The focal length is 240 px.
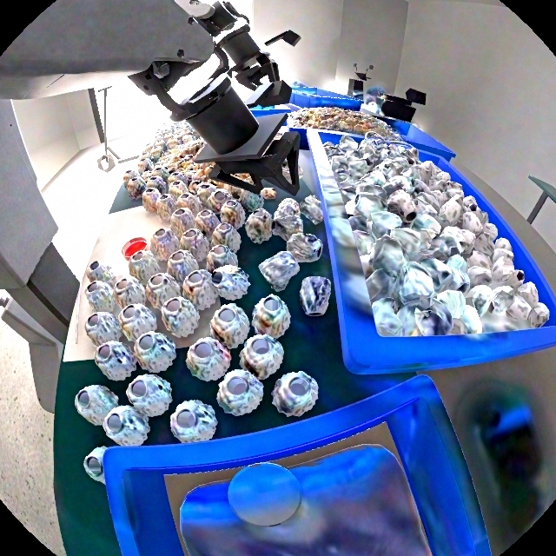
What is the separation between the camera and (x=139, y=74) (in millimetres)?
123

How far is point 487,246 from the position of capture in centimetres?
29.1

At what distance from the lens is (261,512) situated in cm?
11.7

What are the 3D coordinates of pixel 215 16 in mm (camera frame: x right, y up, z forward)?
(-109, 460, 241)

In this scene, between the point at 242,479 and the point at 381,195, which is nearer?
the point at 242,479

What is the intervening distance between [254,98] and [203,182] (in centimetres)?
22.4

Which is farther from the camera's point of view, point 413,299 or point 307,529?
point 413,299

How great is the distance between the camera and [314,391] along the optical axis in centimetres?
19.2

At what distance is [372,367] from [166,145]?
2.387ft

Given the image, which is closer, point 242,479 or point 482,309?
point 242,479

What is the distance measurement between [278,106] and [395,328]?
96.4cm

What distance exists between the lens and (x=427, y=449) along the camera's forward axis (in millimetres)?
136

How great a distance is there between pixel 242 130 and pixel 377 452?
308mm

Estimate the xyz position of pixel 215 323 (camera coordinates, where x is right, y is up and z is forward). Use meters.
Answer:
(-0.058, -0.042, 0.217)

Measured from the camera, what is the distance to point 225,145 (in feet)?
0.697

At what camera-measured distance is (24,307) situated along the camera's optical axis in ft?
1.094

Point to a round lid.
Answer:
(255,499)

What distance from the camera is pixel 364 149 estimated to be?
0.418 meters
